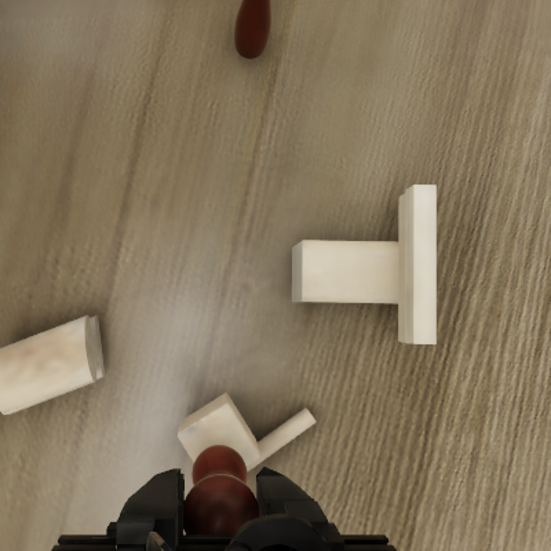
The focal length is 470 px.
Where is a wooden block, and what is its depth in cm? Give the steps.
Pixel: (362, 281)
Opposite edges: (292, 270), (397, 272)
Span in pixels = sqrt((397 - 292)**2 + (272 - 270)**2) = 105 px
Real span ~ 5.0 cm
Depth = focal length * real span / span in pixels = 470 * 5.0 / 105 = 22.4 cm
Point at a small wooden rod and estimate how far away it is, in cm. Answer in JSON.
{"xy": [283, 435], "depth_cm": 24.1}
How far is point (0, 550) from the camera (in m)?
0.247
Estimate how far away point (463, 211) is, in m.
0.256
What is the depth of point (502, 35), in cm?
26.2
